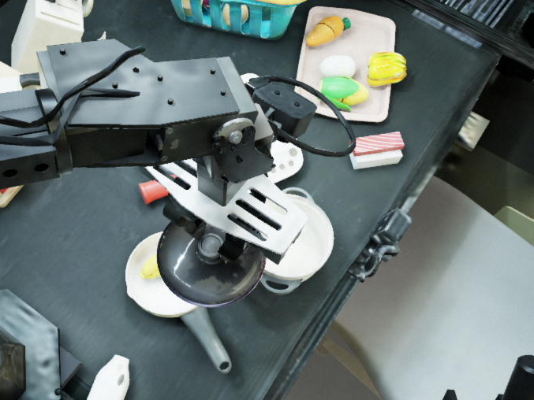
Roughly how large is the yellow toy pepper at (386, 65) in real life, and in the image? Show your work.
Physical size: about 5.5 cm
Edges: (369, 65), (405, 65)
Size in pixels = 405 - 369 = 36 px
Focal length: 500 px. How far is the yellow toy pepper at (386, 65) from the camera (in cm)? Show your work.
Depth = focal length * physical size / size in pixels = 500 * 5.5 / 36 = 76.4 cm
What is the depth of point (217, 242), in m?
0.514
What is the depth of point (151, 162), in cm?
30.1
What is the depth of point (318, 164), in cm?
75.4
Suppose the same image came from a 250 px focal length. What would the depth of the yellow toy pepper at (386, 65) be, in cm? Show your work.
Depth = focal length * physical size / size in pixels = 250 * 5.5 / 36 = 38.2 cm
